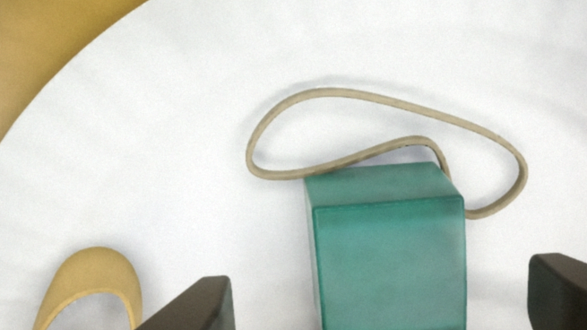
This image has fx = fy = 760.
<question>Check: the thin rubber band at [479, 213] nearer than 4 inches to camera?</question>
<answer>No</answer>
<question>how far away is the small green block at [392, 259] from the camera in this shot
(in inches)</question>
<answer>6.1 inches</answer>
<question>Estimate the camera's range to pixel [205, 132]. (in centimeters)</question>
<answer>16.7 centimeters</answer>
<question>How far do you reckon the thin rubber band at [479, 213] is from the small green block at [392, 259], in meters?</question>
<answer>0.032 meters</answer>
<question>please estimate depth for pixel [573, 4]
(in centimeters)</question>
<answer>15.2 centimeters</answer>
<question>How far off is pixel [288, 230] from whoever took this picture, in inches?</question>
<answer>7.1 inches</answer>
